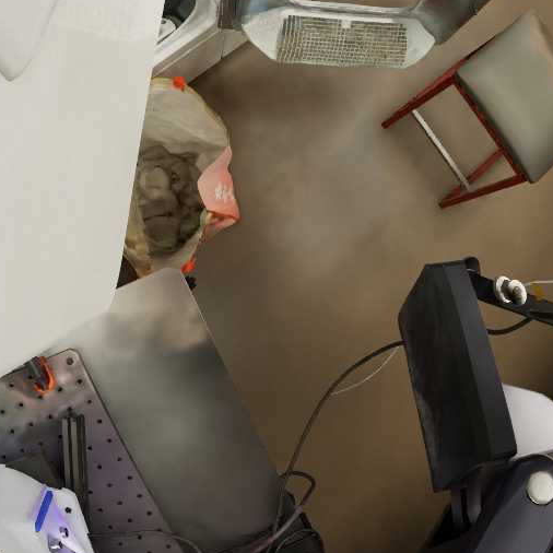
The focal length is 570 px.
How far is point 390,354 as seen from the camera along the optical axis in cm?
178.8

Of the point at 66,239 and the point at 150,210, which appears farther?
the point at 150,210

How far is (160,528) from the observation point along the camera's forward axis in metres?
0.62

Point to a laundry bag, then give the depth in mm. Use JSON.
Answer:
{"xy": [165, 131], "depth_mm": 1436}

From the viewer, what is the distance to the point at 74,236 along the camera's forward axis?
5.01 inches

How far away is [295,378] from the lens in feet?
5.72

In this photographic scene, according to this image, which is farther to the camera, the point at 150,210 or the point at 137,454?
the point at 150,210

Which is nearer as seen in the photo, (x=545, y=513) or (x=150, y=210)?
(x=545, y=513)

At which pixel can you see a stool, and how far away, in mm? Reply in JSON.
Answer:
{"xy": [517, 63], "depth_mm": 1269}

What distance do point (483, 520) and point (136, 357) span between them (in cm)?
58.3

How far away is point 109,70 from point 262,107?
1626mm

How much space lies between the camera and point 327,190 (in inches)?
68.23

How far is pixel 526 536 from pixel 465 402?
0.92 inches

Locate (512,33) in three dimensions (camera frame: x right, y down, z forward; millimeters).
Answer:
(627, -590, 1278)

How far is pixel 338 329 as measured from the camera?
175.7 cm

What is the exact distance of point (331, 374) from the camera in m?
1.76

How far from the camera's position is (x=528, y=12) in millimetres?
1297

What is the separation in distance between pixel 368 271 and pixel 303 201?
302 mm

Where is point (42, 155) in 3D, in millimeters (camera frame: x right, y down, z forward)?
(-40, -20, 89)
